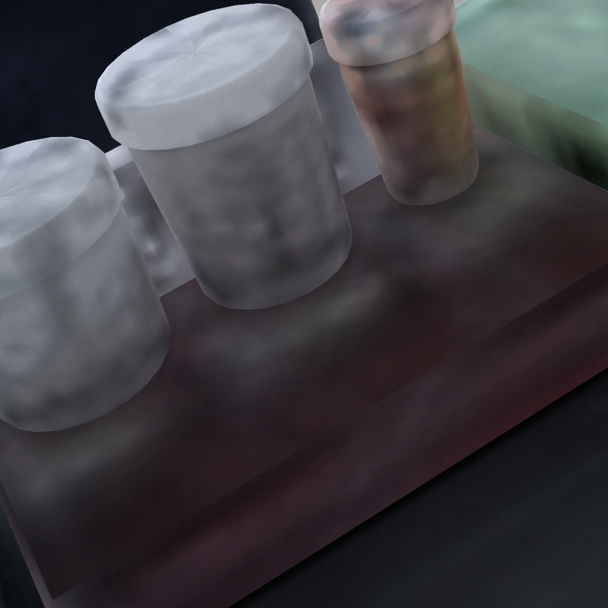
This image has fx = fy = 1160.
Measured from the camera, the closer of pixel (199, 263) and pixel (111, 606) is pixel (111, 606).
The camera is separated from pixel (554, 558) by 22.3 cm.
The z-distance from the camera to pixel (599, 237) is 25.3 cm.
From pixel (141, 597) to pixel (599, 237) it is 12.3 cm.
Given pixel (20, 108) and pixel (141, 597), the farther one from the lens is pixel (20, 108).
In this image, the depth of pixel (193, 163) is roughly 24.5 cm.
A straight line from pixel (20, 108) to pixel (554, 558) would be 51.7 cm long.
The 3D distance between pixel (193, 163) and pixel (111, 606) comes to 9.2 cm.
